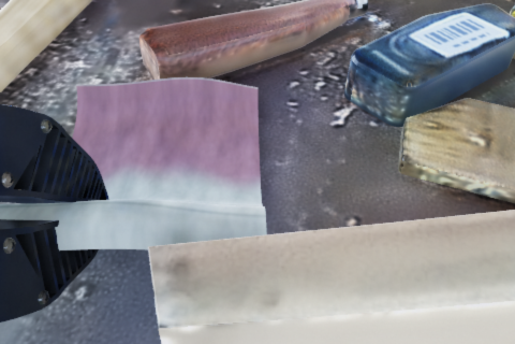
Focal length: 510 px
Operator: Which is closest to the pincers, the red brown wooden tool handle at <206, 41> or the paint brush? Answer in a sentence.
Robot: I'd say the red brown wooden tool handle.
